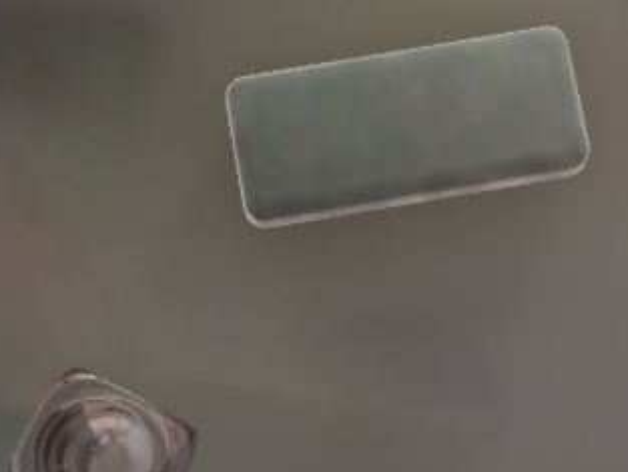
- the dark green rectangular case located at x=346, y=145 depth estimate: 58 centimetres
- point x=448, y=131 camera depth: 58 centimetres
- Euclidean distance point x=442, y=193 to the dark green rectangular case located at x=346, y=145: 5 centimetres
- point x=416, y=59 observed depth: 59 centimetres
